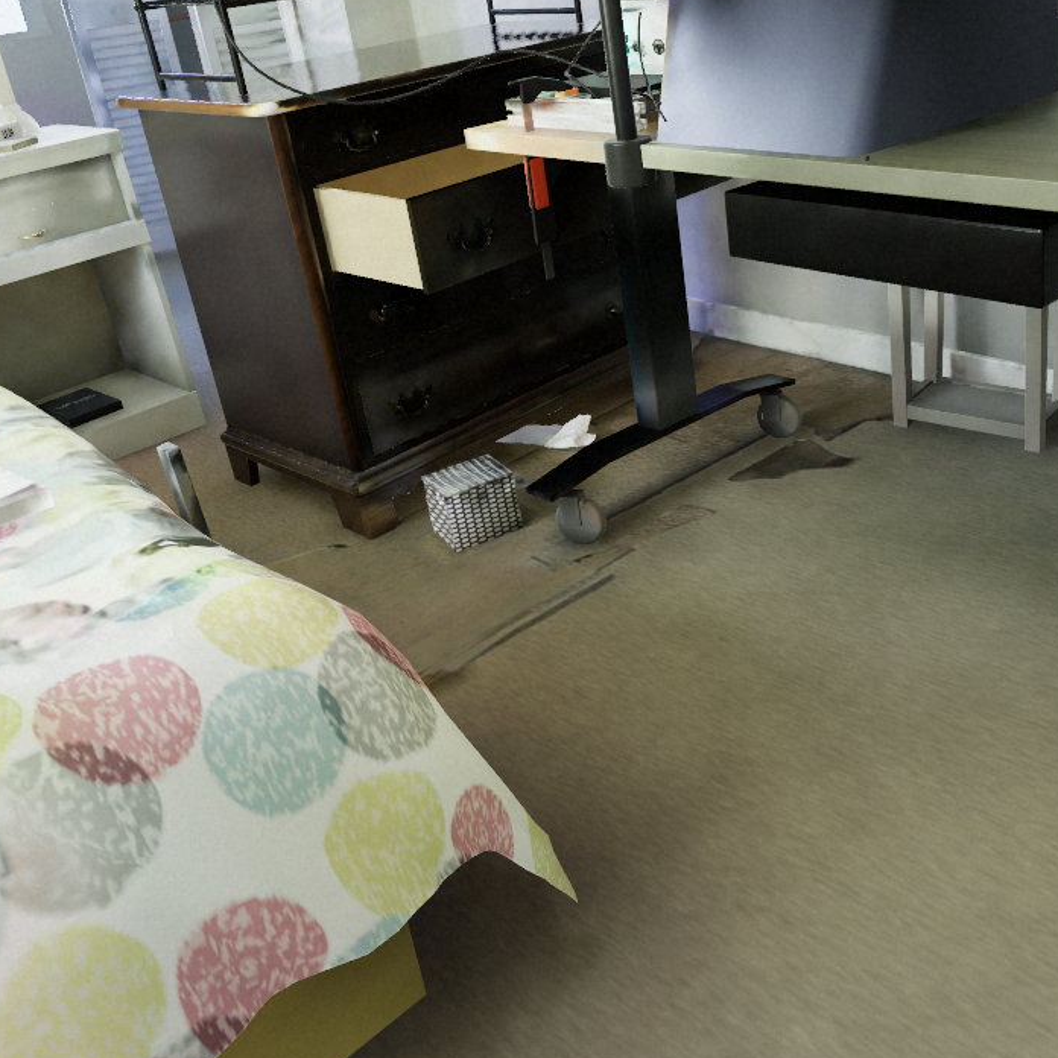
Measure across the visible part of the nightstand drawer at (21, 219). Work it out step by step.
Actual span ≈ 14.5 cm
Opposite edges: (10, 176), (29, 247)
Apparent span = √((29 − 10)² + (247 − 176)²) = 73 px
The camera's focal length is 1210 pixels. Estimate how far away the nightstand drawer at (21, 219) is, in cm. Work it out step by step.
Depth = focal length × actual span / apparent span = 1210 × 14.5 / 73 = 240.3 cm
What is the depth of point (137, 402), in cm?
275.2
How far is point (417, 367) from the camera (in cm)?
223.5
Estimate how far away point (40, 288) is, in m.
2.813
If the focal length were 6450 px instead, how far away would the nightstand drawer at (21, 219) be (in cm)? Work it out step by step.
Depth = focal length × actual span / apparent span = 6450 × 14.5 / 73 = 1281.2 cm
